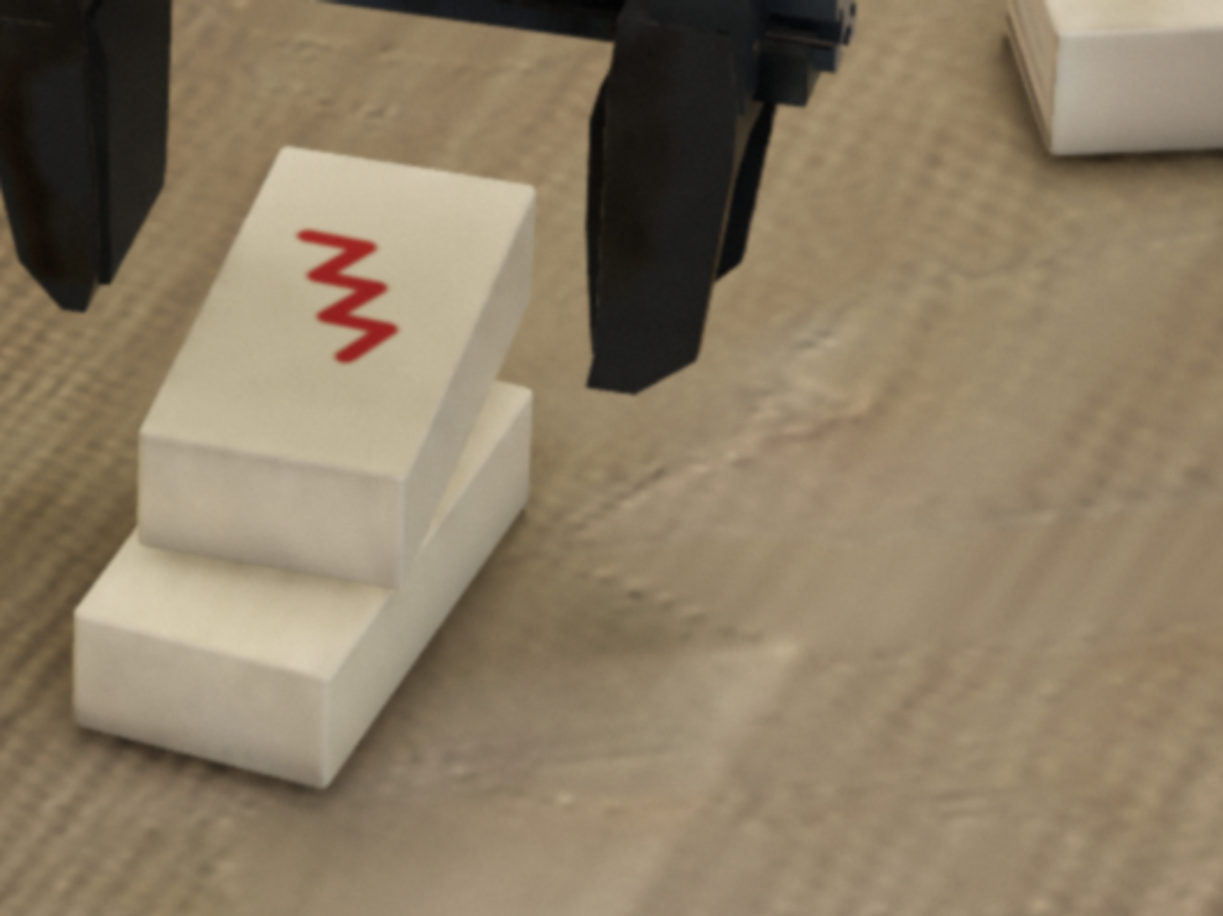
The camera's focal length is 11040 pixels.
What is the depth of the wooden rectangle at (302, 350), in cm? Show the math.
True size ≈ 3.2 cm
Edges: (201, 305), (473, 426)
Size in the image = √((473 - 201)² + (426 - 305)²) = 298 px
Depth = focal length × true size / size in the image = 11040 × 3.2 / 298 = 118.6 cm
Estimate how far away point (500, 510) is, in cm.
120.3
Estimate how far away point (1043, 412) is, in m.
1.231
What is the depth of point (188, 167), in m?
1.268
